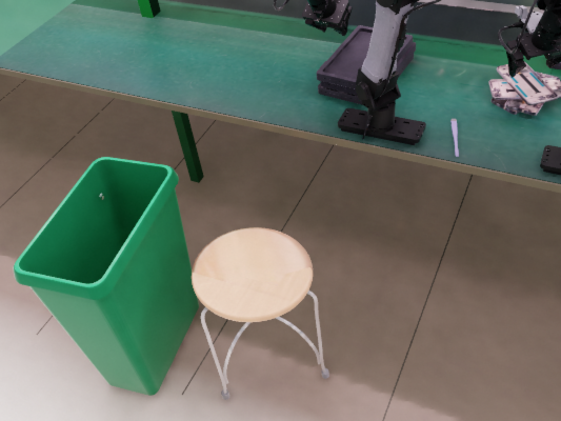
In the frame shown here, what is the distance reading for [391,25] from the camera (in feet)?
3.931

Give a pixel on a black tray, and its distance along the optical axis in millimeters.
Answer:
(322, 92), 1565 millimeters

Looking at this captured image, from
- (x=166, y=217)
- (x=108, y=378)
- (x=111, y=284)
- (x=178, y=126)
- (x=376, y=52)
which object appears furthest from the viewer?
(x=178, y=126)

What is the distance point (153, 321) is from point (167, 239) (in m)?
0.234

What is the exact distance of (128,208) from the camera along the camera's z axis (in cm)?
182.7

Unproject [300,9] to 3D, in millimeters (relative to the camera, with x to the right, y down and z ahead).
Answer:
(62, -628, 1906)

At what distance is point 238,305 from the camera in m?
1.484

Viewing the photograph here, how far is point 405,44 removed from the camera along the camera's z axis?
5.176 feet

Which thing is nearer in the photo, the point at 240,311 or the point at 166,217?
the point at 240,311

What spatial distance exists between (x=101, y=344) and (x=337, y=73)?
0.947m

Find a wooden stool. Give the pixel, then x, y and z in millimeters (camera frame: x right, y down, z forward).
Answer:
(234,291), at (-116, 201, 1517)

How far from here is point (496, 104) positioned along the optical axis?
1466 mm

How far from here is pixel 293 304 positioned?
1483mm

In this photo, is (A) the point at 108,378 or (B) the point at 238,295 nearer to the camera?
(B) the point at 238,295

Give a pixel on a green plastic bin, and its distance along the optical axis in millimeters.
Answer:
[98,241], 1756 millimeters

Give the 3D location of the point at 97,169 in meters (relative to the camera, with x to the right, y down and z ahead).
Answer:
(-0.515, -0.114, 1.712)

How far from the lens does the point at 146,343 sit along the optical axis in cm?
169.2

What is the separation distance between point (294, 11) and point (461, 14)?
506mm

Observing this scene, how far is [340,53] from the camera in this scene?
5.246 ft

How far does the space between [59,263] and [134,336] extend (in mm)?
274
